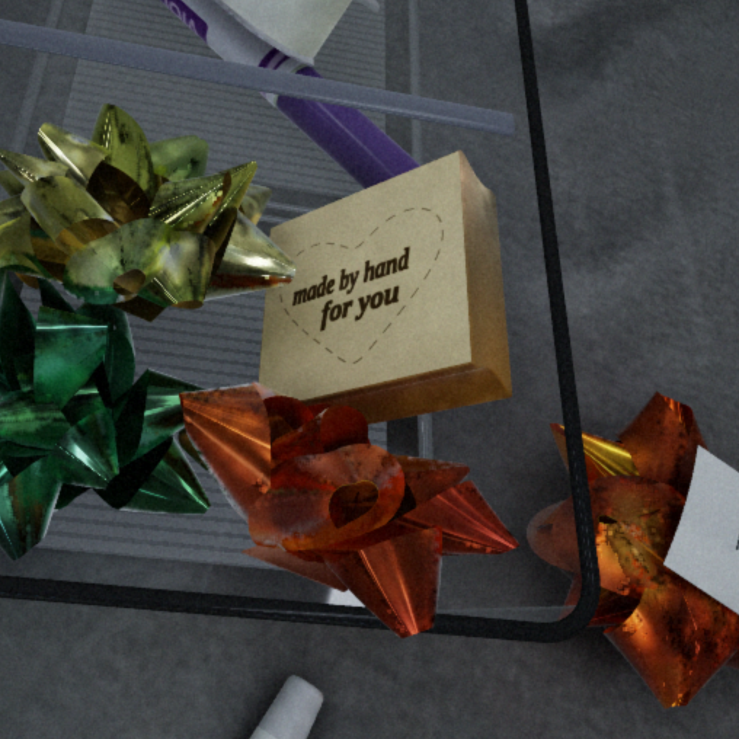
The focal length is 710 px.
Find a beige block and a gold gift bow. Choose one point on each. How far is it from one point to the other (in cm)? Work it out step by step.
Beige block: at (390, 271), depth ~ 14.8 cm
Gold gift bow: at (77, 226), depth ~ 14.9 cm
Gap across the image ~ 6.6 cm
Depth gap = 14.9 - 14.8 = 0.1 cm
Distance = sqrt(gap across the image**2 + depth gap**2) = sqrt(6.6**2 + 0.1**2) = 6.6 cm
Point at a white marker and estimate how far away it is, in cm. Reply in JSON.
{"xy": [285, 720], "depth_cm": 13.8}
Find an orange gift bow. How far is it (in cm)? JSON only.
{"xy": [697, 565], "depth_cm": 13.9}
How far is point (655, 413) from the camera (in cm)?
16.2
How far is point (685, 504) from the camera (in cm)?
14.2
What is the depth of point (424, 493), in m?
0.12
